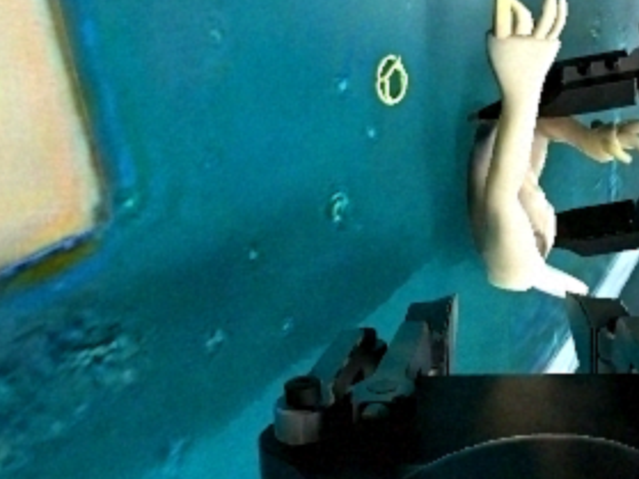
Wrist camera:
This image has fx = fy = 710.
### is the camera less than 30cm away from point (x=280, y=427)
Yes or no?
yes

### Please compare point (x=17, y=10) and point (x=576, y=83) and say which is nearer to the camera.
point (x=17, y=10)

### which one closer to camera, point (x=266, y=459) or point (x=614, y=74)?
point (x=266, y=459)

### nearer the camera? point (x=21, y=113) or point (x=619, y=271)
point (x=21, y=113)

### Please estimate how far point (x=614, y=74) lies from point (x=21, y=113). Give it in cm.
roughly 18.3cm

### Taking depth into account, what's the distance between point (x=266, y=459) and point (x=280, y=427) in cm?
roughly 0.5cm

